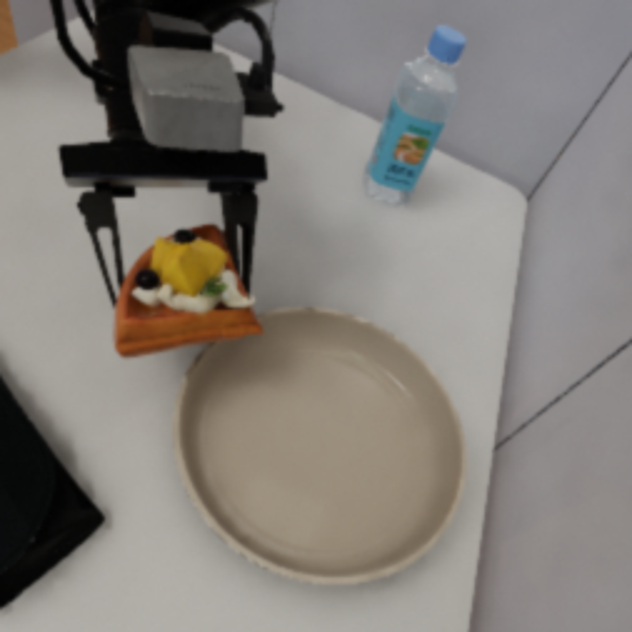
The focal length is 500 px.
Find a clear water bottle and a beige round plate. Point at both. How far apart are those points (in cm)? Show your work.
Clear water bottle: pixel (400, 131), depth ≈ 49.7 cm
Beige round plate: pixel (373, 423), depth ≈ 39.6 cm
Difference across the image ≈ 27.9 cm
Depth difference = 49.7 - 39.6 = 10.1 cm
Total distance = √(difference across the image² + depth difference²) = √(27.9² + 10.1²) = 29.7 cm
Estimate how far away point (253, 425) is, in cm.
36.4
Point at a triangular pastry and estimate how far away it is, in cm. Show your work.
Location: (206, 308)
Edge pixels: (117, 300), (239, 278)
Size in pixels = √((239 - 117)² + (300 - 278)²) = 124 px
Actual size ≈ 7.1 cm
Depth = focal length × actual size / size in pixels = 500 × 7.1 / 124 = 28.6 cm
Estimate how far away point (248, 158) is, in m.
0.292
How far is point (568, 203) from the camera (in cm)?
52.5
